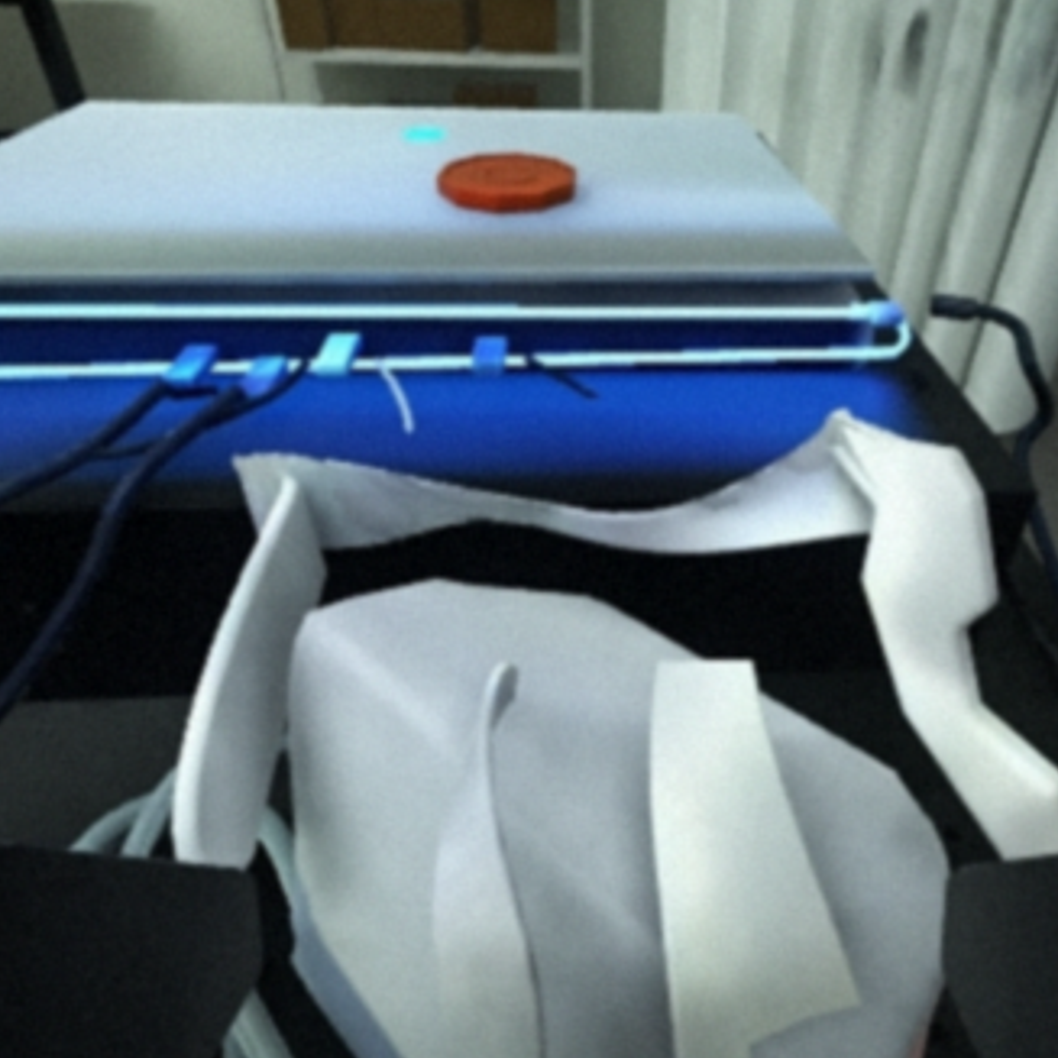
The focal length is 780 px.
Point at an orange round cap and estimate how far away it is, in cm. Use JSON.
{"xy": [470, 189], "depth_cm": 33.3}
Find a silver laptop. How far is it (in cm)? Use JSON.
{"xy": [228, 276], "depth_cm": 27.5}
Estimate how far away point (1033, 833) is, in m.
0.192
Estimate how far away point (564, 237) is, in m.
0.316
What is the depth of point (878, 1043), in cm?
12.0
